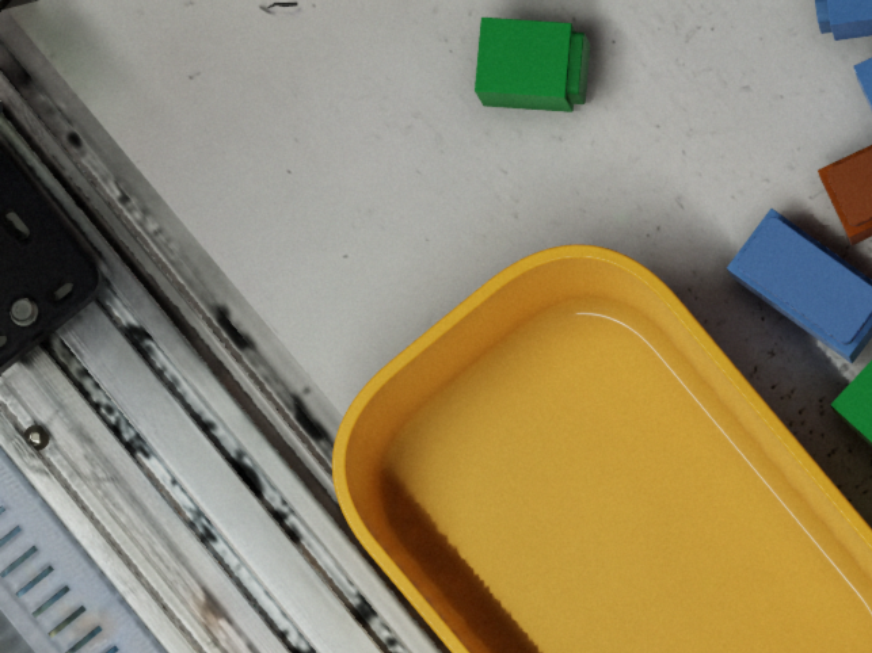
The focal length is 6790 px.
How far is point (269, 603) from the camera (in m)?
2.846
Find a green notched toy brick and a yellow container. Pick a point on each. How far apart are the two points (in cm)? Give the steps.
Green notched toy brick: at (525, 62), depth ≈ 282.8 cm
Yellow container: at (574, 412), depth ≈ 283.8 cm
Gap in the image plane ≈ 14.7 cm
Depth gap = 283.8 − 282.8 = 1.0 cm
Distance = √(gap in the image plane² + depth gap²) = √(14.7² + 1.0²) = 14.7 cm
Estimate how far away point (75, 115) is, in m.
2.890
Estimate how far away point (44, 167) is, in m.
2.869
